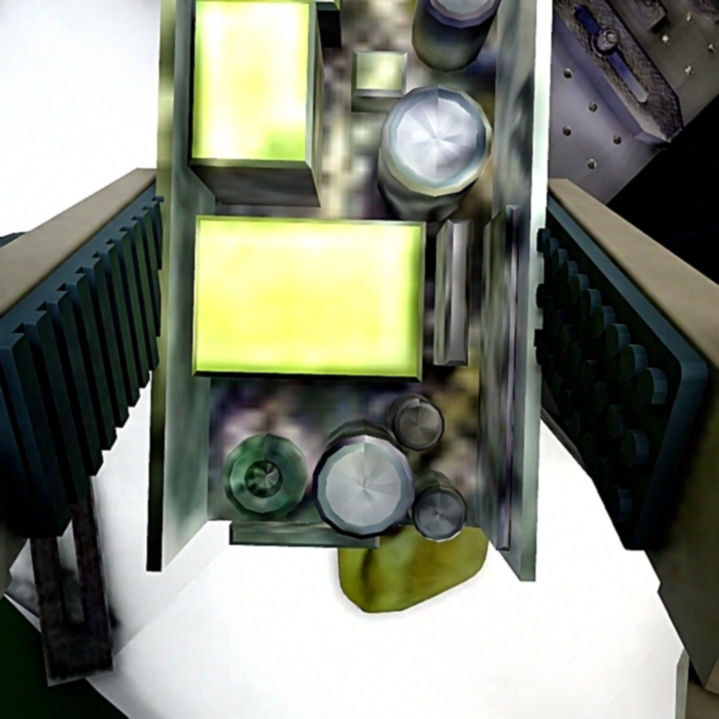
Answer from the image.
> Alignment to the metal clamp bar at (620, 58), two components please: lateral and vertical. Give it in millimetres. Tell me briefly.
Just 158 millimetres to the right and 0 millimetres up.
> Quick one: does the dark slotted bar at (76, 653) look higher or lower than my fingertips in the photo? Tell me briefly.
The dark slotted bar at (76, 653) is lower in the photo.
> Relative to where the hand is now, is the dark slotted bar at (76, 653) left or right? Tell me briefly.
Left, I think.
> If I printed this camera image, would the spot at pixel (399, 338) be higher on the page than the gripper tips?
No.
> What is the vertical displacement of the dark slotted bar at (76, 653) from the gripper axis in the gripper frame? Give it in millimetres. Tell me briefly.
Estimate: 249 millimetres down.
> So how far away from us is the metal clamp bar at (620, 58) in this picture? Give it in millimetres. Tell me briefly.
It's about 400 millimetres away.
